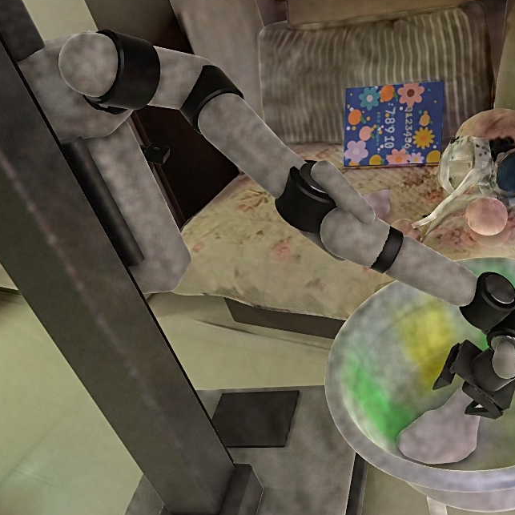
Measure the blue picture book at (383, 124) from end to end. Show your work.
Physical span ≈ 29.3 cm
Edges: (344, 126), (442, 122)
Span in pixels = √((442 - 344)² + (126 - 122)²) = 98 px
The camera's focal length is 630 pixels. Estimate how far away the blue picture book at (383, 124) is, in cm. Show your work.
Depth = focal length · physical span / span in pixels = 630 · 29.3 / 98 = 188.4 cm
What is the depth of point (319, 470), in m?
1.26
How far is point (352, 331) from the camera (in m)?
1.11
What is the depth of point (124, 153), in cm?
92.2
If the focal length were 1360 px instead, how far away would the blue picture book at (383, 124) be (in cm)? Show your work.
Depth = focal length · physical span / span in pixels = 1360 · 29.3 / 98 = 406.6 cm
